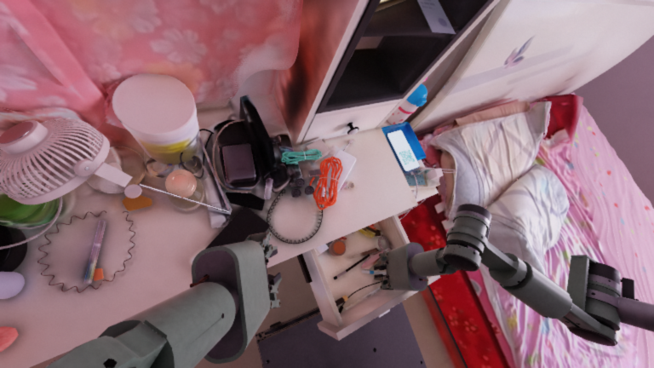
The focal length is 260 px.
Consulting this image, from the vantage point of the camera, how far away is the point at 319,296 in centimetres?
64.0

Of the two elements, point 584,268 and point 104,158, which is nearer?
point 104,158

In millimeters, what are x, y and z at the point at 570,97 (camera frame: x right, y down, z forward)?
(1318, -469, 1389)

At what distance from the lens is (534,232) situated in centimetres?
106.1

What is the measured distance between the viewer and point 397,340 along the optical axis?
0.92 m

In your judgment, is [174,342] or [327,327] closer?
[174,342]

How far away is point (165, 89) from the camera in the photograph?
434 millimetres

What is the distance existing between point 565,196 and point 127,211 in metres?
1.74

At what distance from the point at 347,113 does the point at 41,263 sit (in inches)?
23.49

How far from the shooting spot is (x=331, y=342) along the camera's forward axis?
0.85 m

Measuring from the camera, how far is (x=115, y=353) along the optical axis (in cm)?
10.3

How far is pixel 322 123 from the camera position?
0.57 metres

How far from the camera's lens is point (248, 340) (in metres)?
0.23

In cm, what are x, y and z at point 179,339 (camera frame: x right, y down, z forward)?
(-7.9, 8.4, 13.8)

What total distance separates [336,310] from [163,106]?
0.53 meters

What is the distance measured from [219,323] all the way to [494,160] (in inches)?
49.12

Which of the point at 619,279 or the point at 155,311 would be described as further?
the point at 619,279
